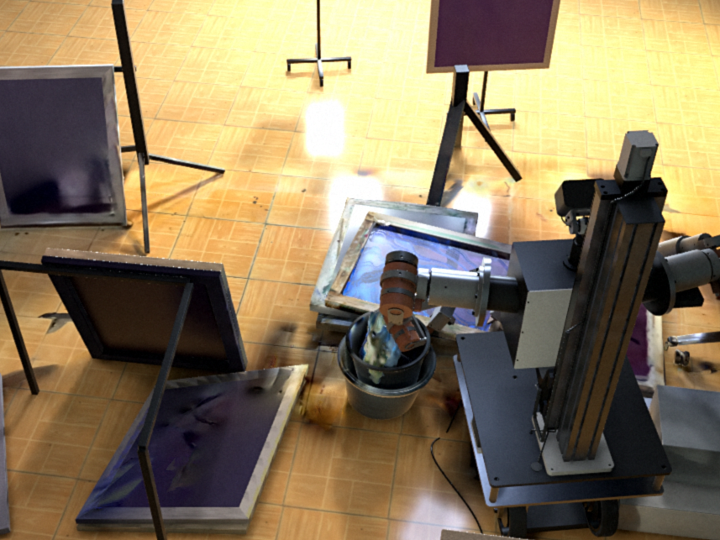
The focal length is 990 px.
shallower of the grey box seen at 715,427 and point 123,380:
the grey box seen at 715,427
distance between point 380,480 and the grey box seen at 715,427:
0.96m
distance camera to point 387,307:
2.45m
